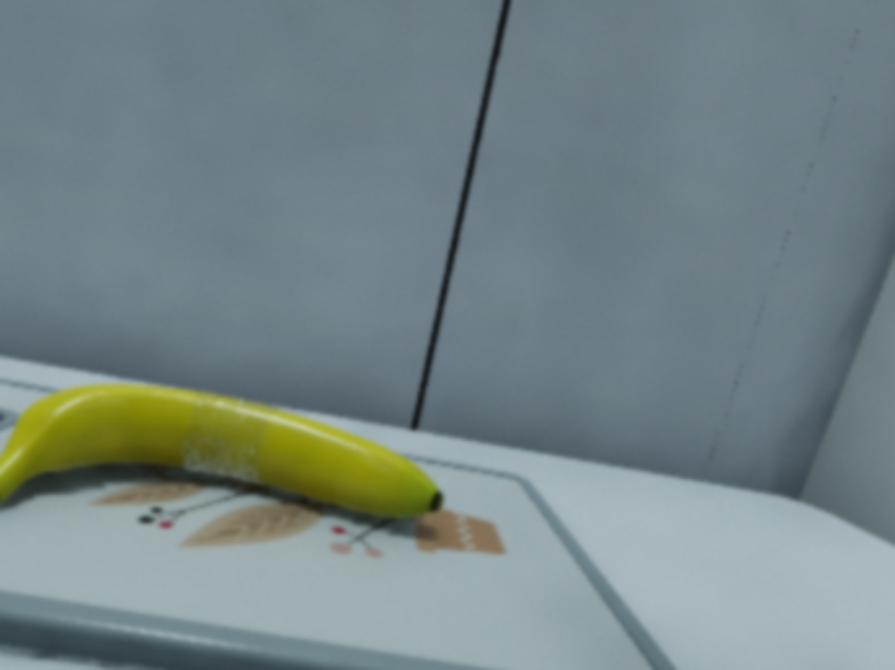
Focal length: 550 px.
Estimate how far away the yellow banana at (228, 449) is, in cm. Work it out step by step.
Real size ≈ 16.0 cm
Endpoints: (5, 444), (399, 454)
Apparent size = √((399 - 5)² + (454 - 444)²) = 394 px
Depth = focal length × real size / apparent size = 550 × 16.0 / 394 = 22.3 cm
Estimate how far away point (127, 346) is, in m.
0.490
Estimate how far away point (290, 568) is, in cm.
20.7
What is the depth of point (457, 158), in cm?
47.2
